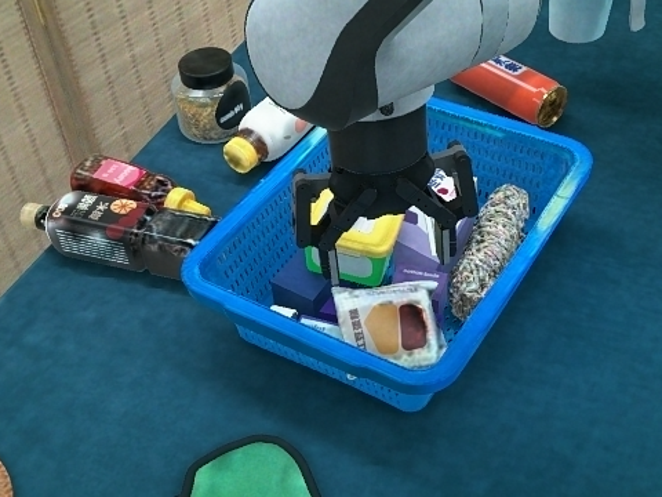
If I drew a straight line from the orange drink can near 533,86 to the clear jar near 207,120, how long would it be? [cm]
37.7
distance from camera to the point at 35,43? [cm]
152.5
Between the clear jar near 207,120 and the dark drink bottle near 113,228, which is nearer the lens?
dark drink bottle
What depth does the camera see the blue basket near 556,184 at? [cm]
91.0
Depth of the point at 453,231 from the viewer? [cm]
74.0
Which is nearest the camera out of the point at 603,145 and the point at 653,291?
point at 653,291
Would you say the orange drink can near 533,86 or the point at 334,178 is farther from the camera?
orange drink can near 533,86
Give an estimate of the distance between the point at 453,231 and the point at 603,145. [cm]
37.6
